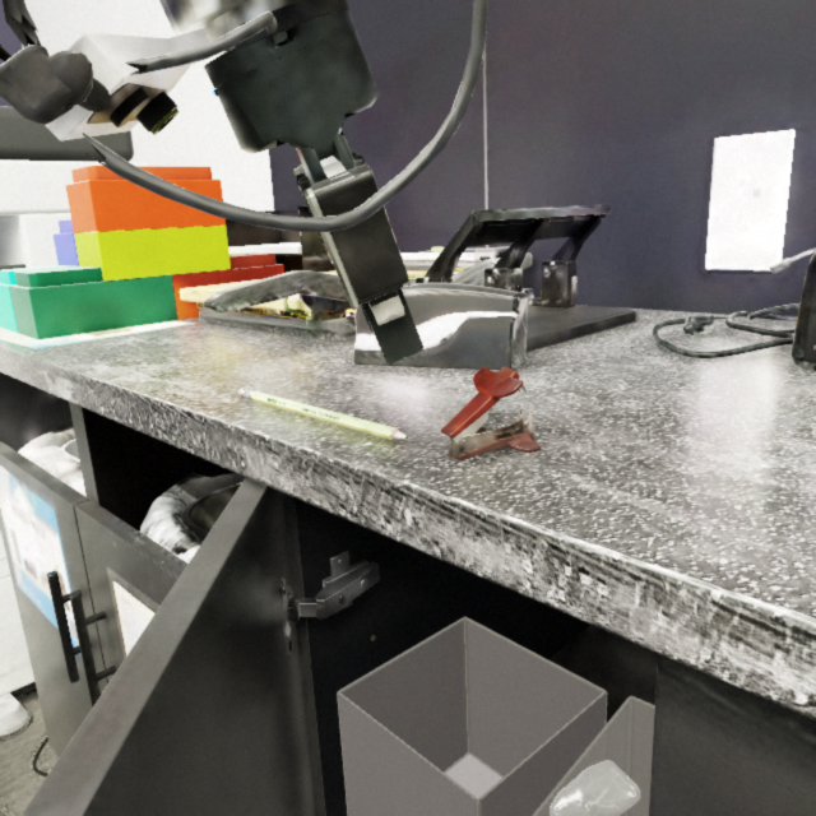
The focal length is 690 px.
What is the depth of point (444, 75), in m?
1.043
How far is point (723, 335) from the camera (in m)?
0.692
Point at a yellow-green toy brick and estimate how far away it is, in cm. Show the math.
Position in the image: (102, 251)
Opposite edges: (151, 229), (153, 276)
Span in the image = √((153 - 151)² + (276 - 229)²) = 47 px
Real span ≈ 6.4 cm
Depth = focal length × real span / span in the image = 690 × 6.4 / 47 = 94.0 cm
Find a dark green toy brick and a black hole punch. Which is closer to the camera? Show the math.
Dark green toy brick: at (86, 306), depth ≈ 91.5 cm
Black hole punch: at (533, 223), depth ≈ 72.3 cm
Depths: 72.3 < 91.5
Closer: black hole punch
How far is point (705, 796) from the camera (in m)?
0.280
